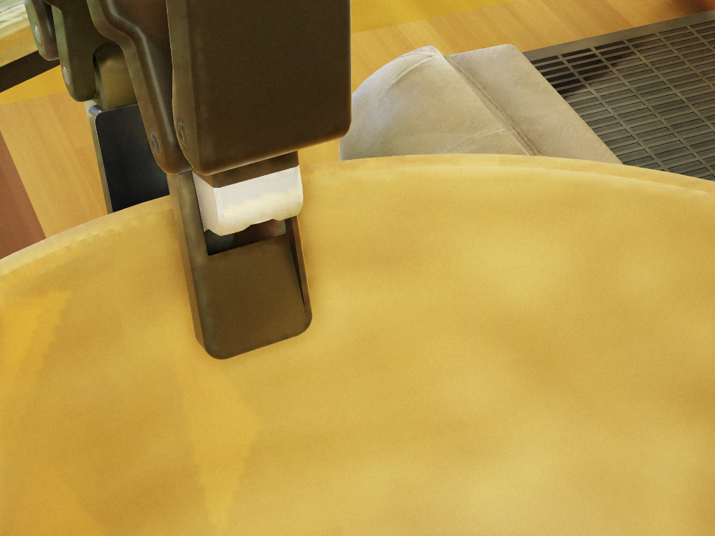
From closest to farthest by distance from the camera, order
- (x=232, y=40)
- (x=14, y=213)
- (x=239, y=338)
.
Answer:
(x=232, y=40)
(x=239, y=338)
(x=14, y=213)

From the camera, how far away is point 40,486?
11.17 inches

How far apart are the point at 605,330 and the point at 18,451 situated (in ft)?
0.407

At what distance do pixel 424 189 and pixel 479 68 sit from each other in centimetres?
94.9

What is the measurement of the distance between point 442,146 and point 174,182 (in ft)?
2.955

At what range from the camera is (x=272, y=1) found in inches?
8.60

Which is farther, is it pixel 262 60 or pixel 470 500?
pixel 470 500

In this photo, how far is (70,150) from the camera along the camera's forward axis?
2.233 meters

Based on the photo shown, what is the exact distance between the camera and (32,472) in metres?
0.282

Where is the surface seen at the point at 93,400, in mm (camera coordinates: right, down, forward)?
(-52, 26, 286)

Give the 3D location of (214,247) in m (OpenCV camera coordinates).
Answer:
(-0.027, -0.004, 0.270)

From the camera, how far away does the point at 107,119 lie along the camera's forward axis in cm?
30.2

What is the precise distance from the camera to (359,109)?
121.8cm

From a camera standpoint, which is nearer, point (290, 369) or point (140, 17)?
point (140, 17)

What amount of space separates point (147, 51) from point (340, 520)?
12.2 centimetres

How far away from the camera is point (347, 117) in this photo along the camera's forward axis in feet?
0.778

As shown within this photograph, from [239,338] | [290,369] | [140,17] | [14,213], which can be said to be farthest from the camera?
[14,213]

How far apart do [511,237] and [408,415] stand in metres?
0.048

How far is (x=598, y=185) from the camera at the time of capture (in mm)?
288

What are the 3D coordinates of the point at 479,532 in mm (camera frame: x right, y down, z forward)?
(27, 59, 322)

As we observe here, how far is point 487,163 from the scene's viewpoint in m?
0.288

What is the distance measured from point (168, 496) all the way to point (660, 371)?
108mm
